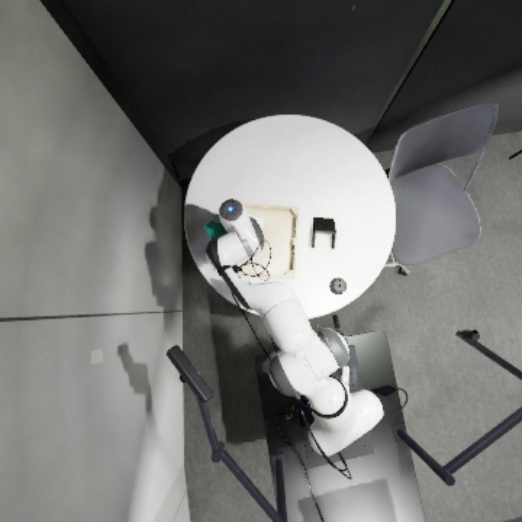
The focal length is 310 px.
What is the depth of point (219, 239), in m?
0.920
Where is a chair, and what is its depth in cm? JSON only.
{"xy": [440, 209], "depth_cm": 163.0}
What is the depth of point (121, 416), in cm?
131.5
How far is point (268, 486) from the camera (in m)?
2.165
